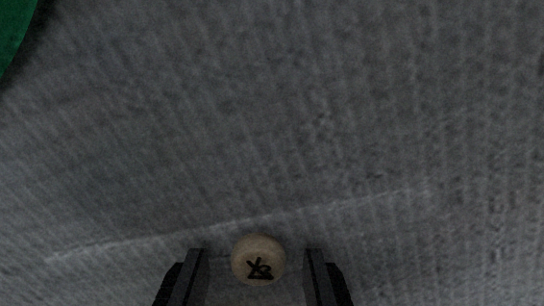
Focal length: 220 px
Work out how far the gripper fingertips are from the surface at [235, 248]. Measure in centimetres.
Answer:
1.3
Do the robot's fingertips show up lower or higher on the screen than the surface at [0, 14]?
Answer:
Lower.
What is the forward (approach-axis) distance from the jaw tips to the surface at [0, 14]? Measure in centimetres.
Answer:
0.9
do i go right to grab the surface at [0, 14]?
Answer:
No.
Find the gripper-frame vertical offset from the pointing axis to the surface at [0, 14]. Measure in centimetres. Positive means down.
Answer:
-9.9
